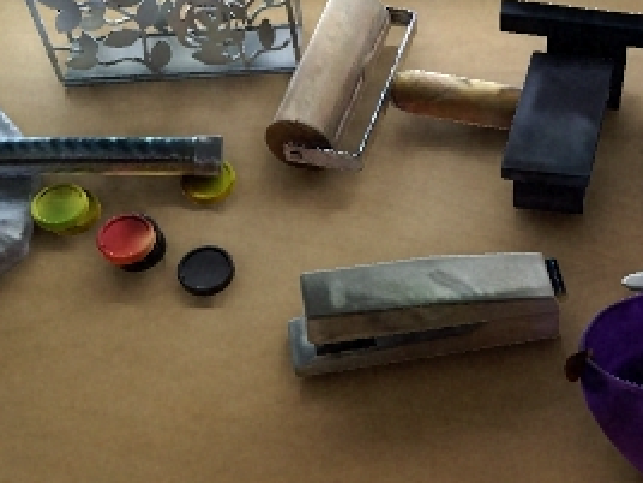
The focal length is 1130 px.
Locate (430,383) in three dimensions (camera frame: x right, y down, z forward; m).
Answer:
(0.055, 0.072, 0.570)

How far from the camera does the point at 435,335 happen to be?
0.569 m

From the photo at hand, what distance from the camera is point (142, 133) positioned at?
27.52 inches

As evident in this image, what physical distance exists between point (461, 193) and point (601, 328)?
14.5 centimetres

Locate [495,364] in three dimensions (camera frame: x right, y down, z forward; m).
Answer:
(0.089, 0.062, 0.572)

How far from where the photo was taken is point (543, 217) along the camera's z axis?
625 millimetres

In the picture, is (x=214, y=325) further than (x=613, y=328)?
Yes

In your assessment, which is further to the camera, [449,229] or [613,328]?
[449,229]

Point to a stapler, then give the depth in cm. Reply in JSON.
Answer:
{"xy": [478, 289], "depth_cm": 54.9}

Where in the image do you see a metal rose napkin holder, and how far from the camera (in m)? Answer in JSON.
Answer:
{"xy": [149, 58], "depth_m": 0.711}

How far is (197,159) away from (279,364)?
0.446 ft

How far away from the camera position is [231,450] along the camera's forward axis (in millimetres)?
561

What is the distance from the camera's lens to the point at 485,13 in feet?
2.397

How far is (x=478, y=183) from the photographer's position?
64.5cm

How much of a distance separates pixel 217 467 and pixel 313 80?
0.229 metres

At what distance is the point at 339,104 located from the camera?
0.652m

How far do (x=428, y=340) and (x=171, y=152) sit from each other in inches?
7.58

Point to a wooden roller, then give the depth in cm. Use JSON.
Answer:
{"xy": [317, 80], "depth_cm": 65.4}

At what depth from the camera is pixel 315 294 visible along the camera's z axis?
21.66 inches

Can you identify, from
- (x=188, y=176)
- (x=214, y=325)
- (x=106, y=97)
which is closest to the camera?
(x=214, y=325)
